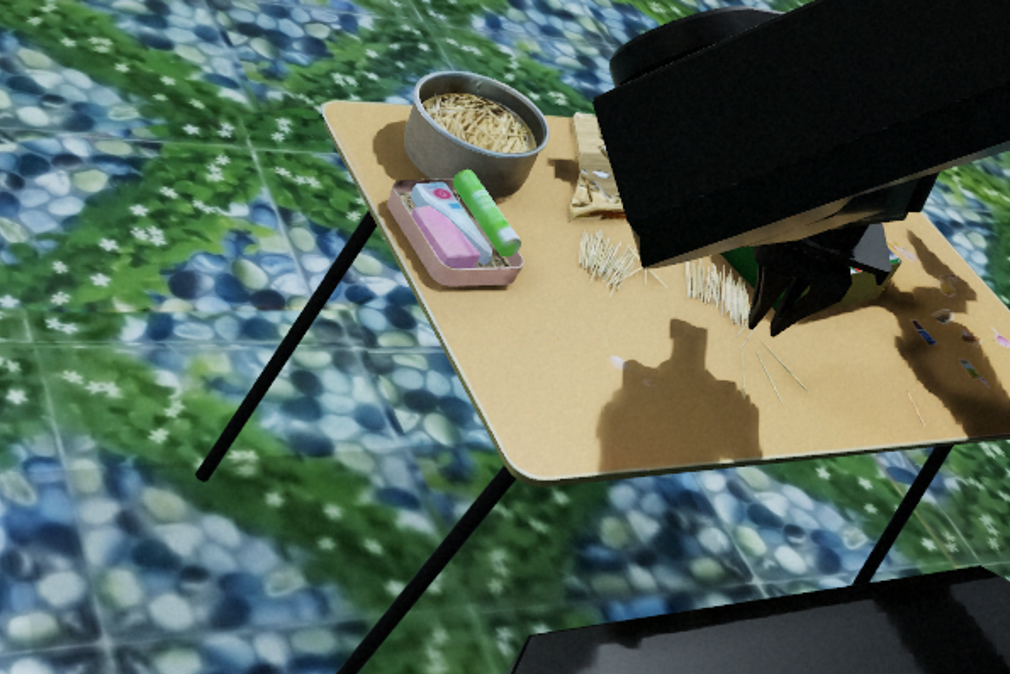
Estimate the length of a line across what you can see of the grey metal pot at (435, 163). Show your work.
True size ≈ 10.7 cm
Edges: (411, 112), (538, 152)
Size in the image = √((538 - 411)² + (152 - 112)²) = 133 px
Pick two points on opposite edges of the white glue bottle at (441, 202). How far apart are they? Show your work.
True size ≈ 5.5 cm
Edges: (415, 185), (473, 222)
Size in the image = √((473 - 415)² + (222 - 185)²) = 69 px
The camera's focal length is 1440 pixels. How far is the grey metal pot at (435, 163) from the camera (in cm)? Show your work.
Depth = focal length × true size / size in the image = 1440 × 10.7 / 133 = 115.8 cm
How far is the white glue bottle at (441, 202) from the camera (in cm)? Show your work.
Depth = focal length × true size / size in the image = 1440 × 5.5 / 69 = 114.8 cm
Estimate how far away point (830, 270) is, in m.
1.011
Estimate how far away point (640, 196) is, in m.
0.684
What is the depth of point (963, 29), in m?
0.590
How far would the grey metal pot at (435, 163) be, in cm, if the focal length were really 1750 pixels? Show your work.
Depth = focal length × true size / size in the image = 1750 × 10.7 / 133 = 140.8 cm
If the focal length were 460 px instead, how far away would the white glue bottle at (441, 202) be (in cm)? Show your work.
Depth = focal length × true size / size in the image = 460 × 5.5 / 69 = 36.7 cm
